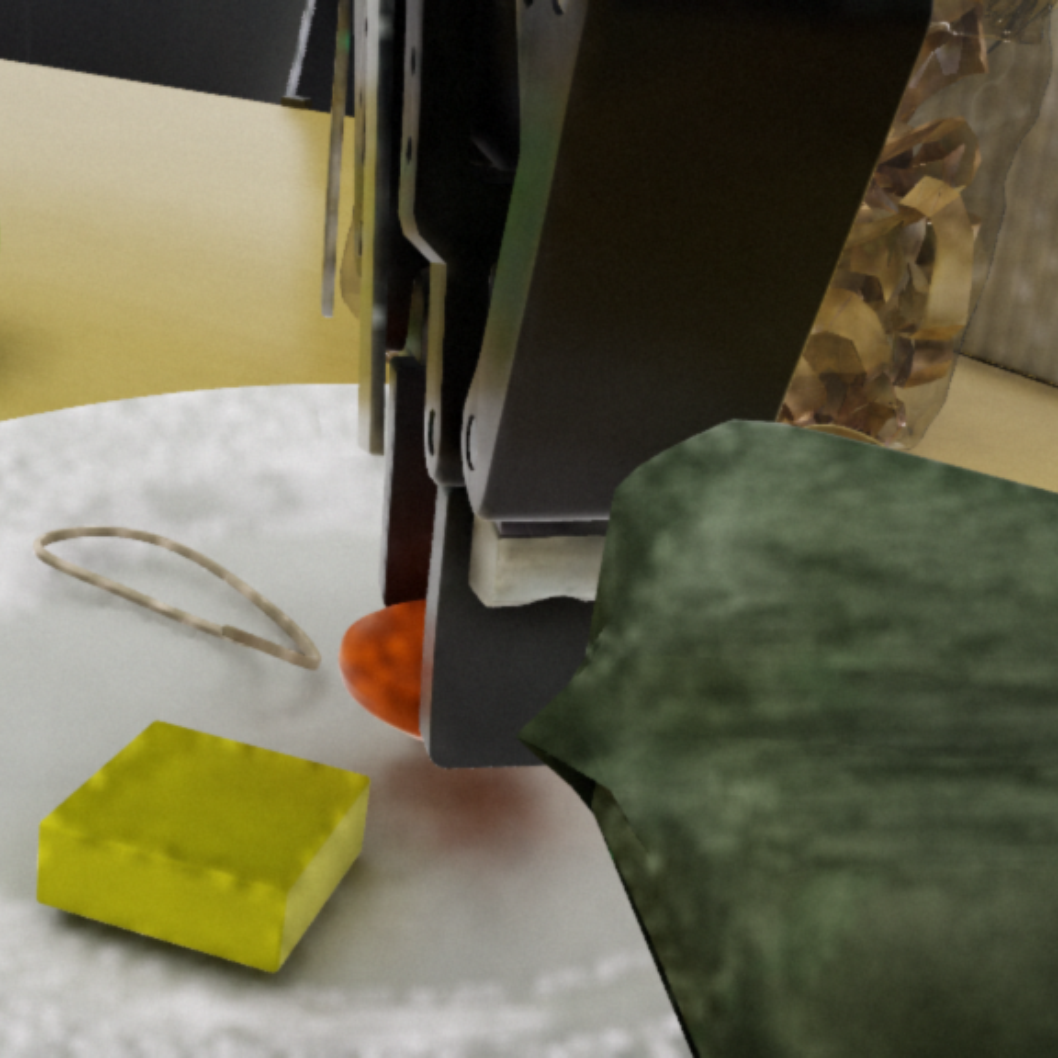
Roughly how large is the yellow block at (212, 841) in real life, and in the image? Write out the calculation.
Actual size ≈ 3.4 cm
Edge pixels: (66, 798), (339, 880)
Size in pixels = √((339 - 66)² + (880 - 798)²) = 285 px
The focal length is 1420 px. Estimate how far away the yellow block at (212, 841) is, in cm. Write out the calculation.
Distance = focal length · actual size / size in pixels = 1420 · 3.4 / 285 = 16.9 cm
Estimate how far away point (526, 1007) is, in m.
0.16
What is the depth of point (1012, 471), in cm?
37.7
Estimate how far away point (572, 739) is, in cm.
7.7
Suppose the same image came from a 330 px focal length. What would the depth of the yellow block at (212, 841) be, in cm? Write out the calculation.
Distance = focal length · actual size / size in pixels = 330 · 3.4 / 285 = 3.9 cm
